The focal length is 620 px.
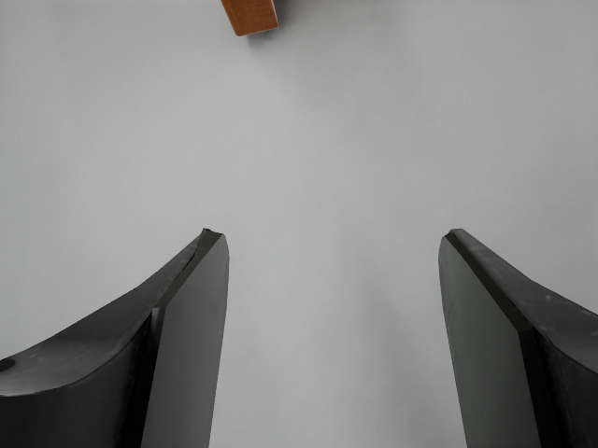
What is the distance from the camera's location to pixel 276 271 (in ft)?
0.984

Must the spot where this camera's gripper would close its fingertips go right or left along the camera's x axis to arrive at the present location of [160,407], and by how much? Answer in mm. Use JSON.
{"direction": "left", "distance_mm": 28}

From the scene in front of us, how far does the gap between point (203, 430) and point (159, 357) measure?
3.9 cm

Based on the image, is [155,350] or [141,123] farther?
[141,123]

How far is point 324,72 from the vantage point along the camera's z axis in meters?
0.290

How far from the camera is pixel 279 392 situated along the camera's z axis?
0.971ft

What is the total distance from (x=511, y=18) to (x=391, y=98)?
5.7 cm

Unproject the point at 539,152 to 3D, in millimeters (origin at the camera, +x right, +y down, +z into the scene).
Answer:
(92, -27, 237)

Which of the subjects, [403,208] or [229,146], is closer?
[403,208]

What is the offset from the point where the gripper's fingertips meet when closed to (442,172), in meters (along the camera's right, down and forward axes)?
(0.052, -0.022, 0.113)

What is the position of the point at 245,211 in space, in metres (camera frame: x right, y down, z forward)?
(-0.027, -0.006, 0.311)

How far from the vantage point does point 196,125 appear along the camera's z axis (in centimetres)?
33.1

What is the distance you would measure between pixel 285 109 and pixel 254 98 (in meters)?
0.020

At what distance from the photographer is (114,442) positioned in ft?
0.272

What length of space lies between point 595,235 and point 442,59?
0.094 metres

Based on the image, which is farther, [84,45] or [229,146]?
[84,45]

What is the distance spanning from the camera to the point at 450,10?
25.8 centimetres

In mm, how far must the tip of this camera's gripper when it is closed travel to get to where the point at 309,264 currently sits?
146

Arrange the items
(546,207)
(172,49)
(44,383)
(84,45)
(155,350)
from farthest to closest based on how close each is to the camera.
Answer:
(84,45), (172,49), (546,207), (155,350), (44,383)

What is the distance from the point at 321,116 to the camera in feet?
0.950

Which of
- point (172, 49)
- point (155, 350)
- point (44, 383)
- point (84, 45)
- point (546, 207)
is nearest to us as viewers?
point (44, 383)

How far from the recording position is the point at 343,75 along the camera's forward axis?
0.284m

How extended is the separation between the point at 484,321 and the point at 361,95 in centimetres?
18.6

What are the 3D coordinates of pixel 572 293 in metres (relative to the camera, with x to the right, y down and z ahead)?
(0.101, 0.026, 0.229)

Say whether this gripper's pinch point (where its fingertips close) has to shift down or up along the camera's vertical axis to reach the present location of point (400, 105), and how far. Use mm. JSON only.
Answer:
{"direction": "up", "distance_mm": 52}

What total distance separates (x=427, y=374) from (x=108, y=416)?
19.7 cm

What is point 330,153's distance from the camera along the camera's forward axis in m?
0.286
